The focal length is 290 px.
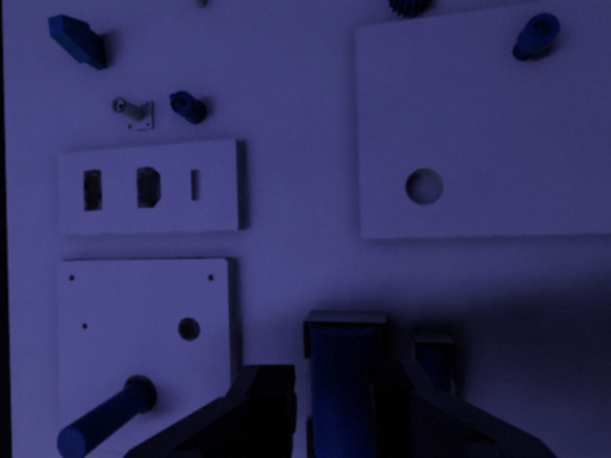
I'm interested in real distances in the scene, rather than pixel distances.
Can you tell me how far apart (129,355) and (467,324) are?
18.7 centimetres

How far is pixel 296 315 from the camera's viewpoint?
163 millimetres

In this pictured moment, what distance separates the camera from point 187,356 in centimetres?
16.8

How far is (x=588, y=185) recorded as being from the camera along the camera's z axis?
122 millimetres

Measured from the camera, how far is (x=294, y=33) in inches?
6.45

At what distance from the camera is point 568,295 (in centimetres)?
13.5

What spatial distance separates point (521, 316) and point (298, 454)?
0.139m

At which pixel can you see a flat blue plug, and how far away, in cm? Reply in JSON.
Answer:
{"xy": [71, 28], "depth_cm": 16.7}

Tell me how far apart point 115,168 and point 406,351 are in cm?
19.4

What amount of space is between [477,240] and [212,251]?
0.473ft

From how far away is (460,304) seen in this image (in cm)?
14.5

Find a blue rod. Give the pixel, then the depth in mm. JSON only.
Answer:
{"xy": [83, 433], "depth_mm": 134}

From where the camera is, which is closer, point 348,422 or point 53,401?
point 348,422

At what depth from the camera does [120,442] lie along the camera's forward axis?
0.579 feet

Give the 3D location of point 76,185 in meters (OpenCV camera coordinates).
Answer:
(-0.136, -0.026, 0.183)

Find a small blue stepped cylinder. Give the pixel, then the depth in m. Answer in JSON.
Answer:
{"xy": [530, 39], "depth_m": 0.114}

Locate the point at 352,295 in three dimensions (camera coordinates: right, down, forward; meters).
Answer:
(0.026, 0.036, 0.157)

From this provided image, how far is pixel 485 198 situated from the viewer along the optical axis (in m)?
0.131

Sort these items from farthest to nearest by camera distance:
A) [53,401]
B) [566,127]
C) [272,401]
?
[53,401] → [566,127] → [272,401]

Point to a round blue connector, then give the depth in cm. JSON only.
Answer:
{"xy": [196, 110], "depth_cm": 16.8}

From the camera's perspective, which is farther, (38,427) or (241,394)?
(38,427)
